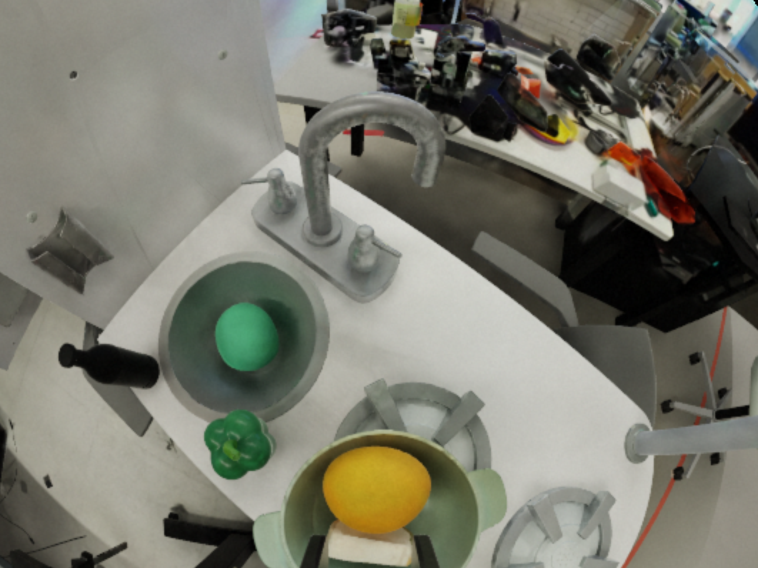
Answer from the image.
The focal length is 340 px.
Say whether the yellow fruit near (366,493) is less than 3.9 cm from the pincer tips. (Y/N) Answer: N
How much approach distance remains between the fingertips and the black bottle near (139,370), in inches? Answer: Around 4.8 in
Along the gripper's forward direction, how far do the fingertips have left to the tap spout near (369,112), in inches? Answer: Around 1.9 in
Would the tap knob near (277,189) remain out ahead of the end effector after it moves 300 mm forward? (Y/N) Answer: N
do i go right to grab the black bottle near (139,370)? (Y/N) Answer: N
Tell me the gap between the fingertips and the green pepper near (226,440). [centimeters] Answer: Around 13.5 cm
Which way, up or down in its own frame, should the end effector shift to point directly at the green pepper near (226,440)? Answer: Up
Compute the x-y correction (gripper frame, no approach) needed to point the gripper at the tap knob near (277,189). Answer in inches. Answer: Left: 3.2 in, up: 8.4 in
